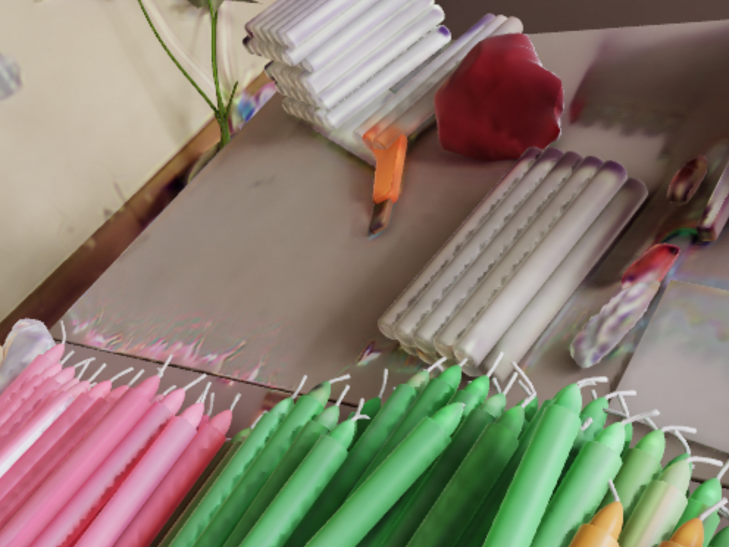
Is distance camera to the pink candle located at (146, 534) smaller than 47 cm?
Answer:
No
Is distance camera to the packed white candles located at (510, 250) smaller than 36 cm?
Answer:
No
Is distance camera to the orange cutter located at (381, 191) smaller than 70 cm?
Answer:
No
